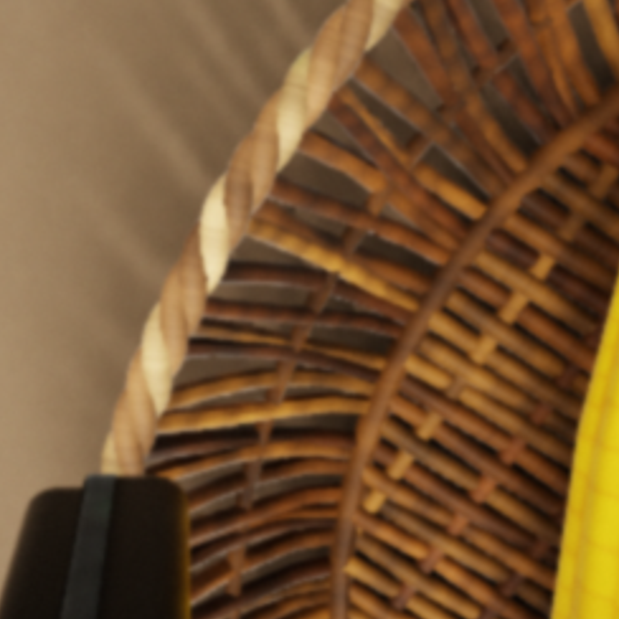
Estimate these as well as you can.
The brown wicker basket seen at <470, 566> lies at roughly 19 cm from the camera.
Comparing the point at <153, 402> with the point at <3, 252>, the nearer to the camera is the point at <153, 402>.
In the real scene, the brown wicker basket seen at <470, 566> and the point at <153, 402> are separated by 8 cm, point to point.
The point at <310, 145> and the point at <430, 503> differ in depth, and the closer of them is the point at <310, 145>.
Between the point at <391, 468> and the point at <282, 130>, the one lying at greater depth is the point at <391, 468>.
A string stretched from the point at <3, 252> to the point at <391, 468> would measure 7 cm.
